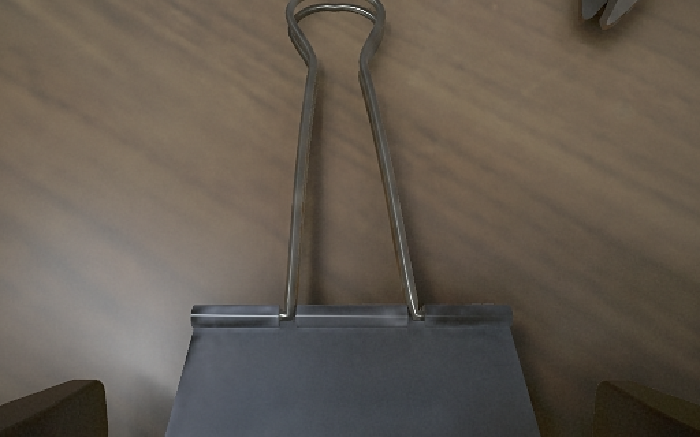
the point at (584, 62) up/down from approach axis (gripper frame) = 5.7 centimeters up
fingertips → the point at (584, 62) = 8.7 centimeters
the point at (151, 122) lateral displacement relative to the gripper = 4.1 centimeters left
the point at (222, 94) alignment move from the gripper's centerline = 2.7 centimeters left, 5.0 centimeters up
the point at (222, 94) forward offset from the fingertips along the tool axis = 3.8 centimeters
